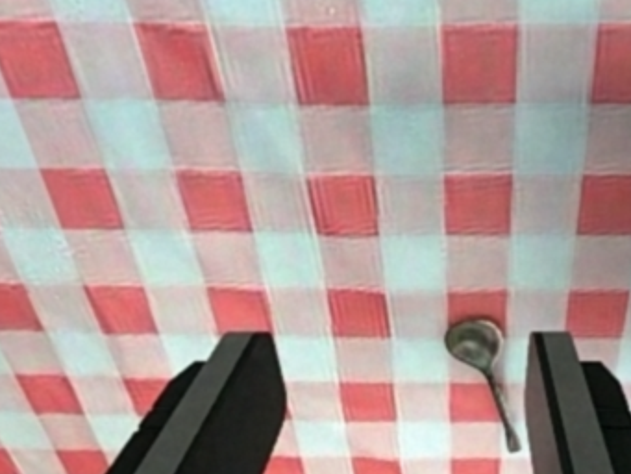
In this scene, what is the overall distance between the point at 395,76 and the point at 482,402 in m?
0.24

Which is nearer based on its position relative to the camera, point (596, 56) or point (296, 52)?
point (596, 56)

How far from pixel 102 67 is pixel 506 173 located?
0.23 metres

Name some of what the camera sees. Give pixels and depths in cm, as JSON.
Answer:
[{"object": "dark spoon", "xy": [463, 341], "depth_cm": 34.9}]

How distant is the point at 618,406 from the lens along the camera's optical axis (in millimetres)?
70

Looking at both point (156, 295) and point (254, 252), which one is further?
point (156, 295)

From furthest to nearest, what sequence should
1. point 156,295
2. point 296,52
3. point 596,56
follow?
point 156,295 → point 296,52 → point 596,56

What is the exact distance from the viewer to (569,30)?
0.25m

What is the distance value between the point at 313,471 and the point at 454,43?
35.1 centimetres

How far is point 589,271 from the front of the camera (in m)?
0.30

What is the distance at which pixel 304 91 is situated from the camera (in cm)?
30.8

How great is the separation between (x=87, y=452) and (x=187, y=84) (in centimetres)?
32.8

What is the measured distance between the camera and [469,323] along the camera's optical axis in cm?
33.5

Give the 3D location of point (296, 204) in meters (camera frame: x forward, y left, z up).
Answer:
(0.340, 0.006, 0.019)

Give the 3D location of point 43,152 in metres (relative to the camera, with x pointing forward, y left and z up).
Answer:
(0.370, 0.149, 0.048)

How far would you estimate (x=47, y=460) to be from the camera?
0.50m

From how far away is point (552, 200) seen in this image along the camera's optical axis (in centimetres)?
29.2

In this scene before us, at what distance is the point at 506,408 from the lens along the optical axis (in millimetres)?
358
